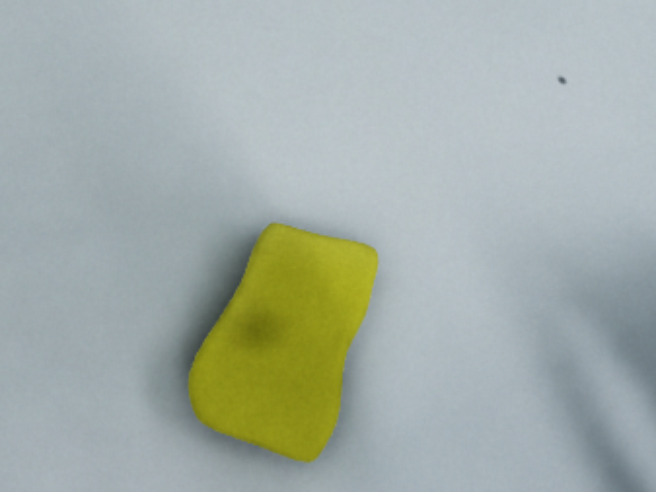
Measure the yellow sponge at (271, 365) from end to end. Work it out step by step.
Physical span ≈ 9.0 cm
Endpoints: (250, 442), (308, 231)
Span in the image = √((308 − 250)² + (442 − 231)²) = 219 px
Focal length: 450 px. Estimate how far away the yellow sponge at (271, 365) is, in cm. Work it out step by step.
Depth = focal length × physical span ÷ span in the image = 450 × 9.0 ÷ 219 = 18.5 cm
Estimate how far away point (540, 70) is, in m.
0.302
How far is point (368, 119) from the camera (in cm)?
26.2
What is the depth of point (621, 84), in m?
0.312
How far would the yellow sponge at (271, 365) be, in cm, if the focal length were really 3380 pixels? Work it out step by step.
Depth = focal length × physical span ÷ span in the image = 3380 × 9.0 ÷ 219 = 138.9 cm
